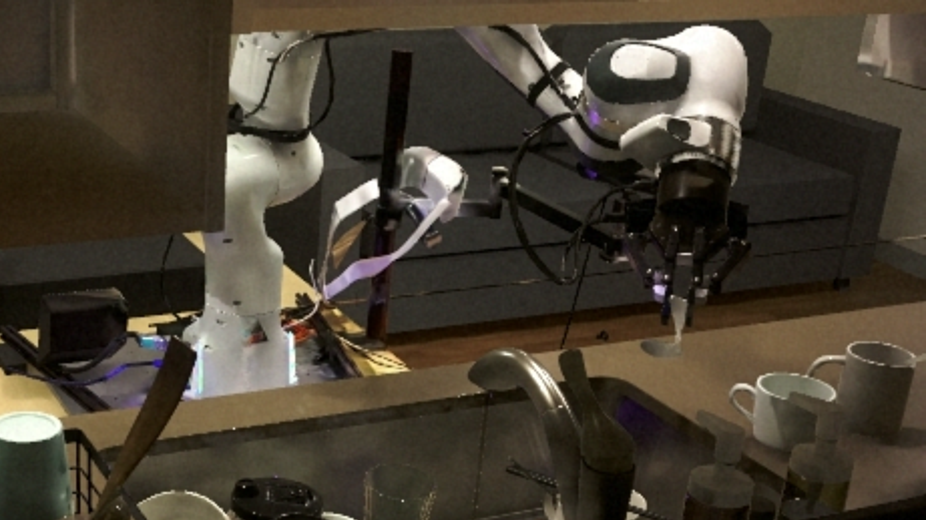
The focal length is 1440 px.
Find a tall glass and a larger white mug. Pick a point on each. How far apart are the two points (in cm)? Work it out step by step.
Tall glass: at (386, 504), depth ~ 170.3 cm
Larger white mug: at (866, 396), depth ~ 172.8 cm
Gap across the image ~ 59.0 cm
Depth gap = 172.8 - 170.3 = 2.5 cm
Straight-line distance = sqrt(gap across the image**2 + depth gap**2) = sqrt(59.0**2 + 2.5**2) = 59.1 cm
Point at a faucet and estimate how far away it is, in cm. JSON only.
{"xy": [601, 508], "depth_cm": 131.7}
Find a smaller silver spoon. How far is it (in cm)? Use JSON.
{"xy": [659, 346], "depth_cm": 160.6}
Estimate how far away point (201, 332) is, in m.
2.095
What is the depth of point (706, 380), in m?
1.887
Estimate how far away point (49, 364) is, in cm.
221.6
